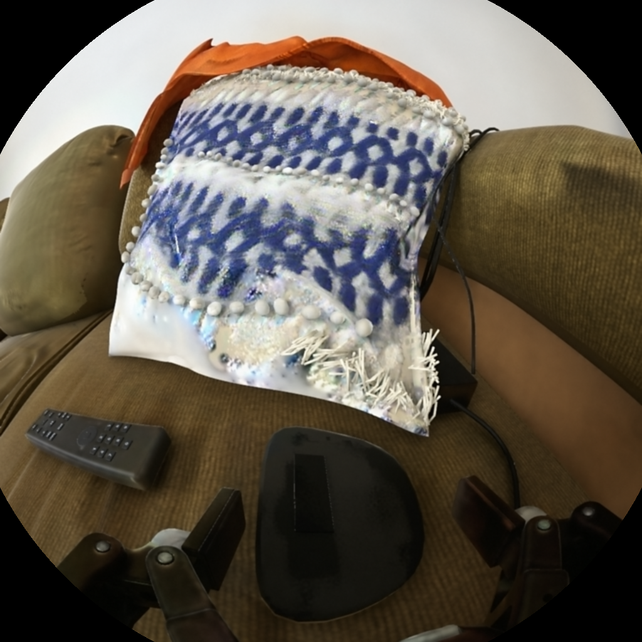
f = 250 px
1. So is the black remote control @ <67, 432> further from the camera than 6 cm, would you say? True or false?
true
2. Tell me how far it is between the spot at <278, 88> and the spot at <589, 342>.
39.7 cm
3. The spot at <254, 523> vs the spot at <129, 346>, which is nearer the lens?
The closer one is the spot at <254, 523>.
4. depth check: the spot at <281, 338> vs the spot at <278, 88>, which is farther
The spot at <278, 88> is further away.
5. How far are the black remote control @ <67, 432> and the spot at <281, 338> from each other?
They're about 19.6 cm apart.
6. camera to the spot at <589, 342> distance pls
It's 10.7 cm away.
